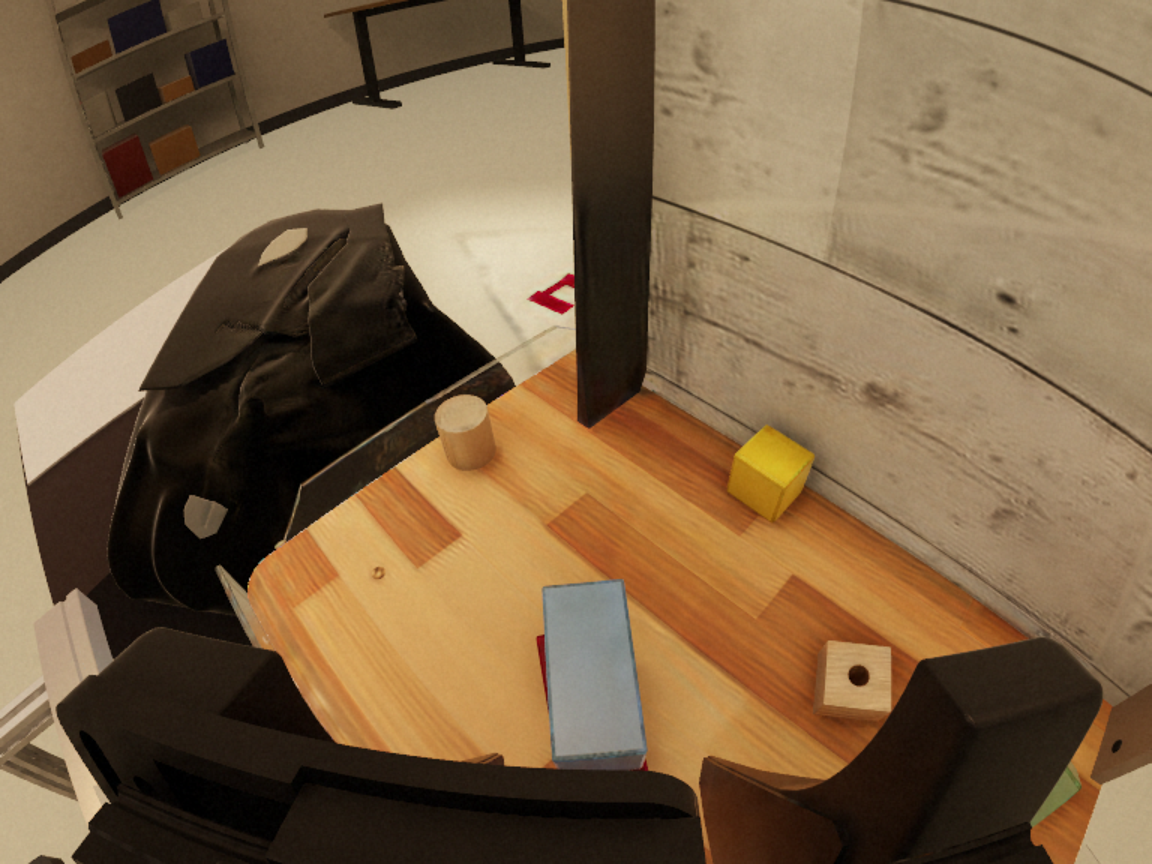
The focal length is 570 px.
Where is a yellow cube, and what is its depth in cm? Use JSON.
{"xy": [780, 468], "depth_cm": 24.9}
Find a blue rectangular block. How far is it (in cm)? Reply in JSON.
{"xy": [594, 681], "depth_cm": 16.0}
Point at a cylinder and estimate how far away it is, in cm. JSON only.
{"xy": [471, 435], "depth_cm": 28.0}
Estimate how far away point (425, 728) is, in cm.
20.3
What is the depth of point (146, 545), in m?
0.31
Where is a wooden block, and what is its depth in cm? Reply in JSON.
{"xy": [875, 671], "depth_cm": 19.4}
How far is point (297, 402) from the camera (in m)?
0.37
